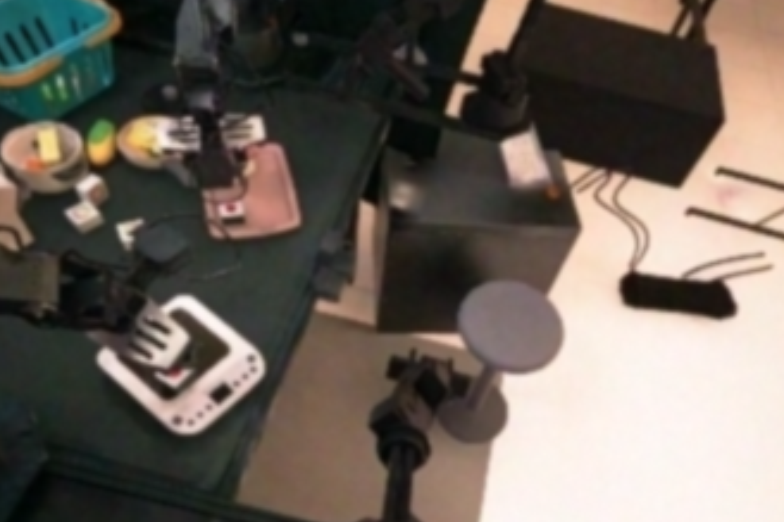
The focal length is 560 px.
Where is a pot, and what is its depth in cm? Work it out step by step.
Position in the image: (22, 144)
Edge pixels: (9, 168), (82, 147)
Size in the image = √((82 - 9)² + (168 - 147)²) = 76 px
Real size ≈ 12.4 cm
Depth = focal length · real size / size in the image = 560 · 12.4 / 76 = 91.4 cm
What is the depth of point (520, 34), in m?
1.046
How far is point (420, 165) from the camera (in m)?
1.481
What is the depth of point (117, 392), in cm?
77.0
